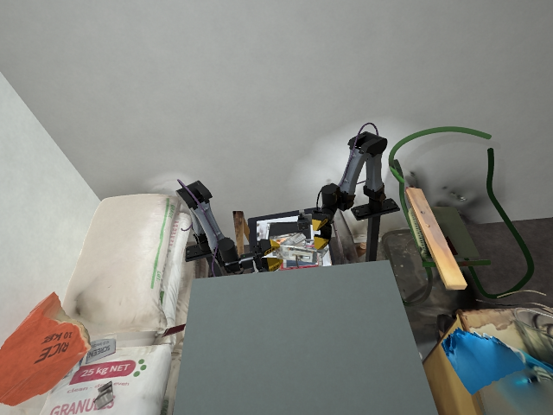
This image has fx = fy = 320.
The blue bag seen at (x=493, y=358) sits 3.2 feet from the camera.
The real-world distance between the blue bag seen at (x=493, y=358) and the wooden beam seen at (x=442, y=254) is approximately 1.4 feet.
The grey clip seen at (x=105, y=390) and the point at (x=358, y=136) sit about 4.5 feet from each other.
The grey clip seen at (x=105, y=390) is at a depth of 4.1 feet.
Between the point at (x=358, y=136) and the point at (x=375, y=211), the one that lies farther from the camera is the point at (x=375, y=211).
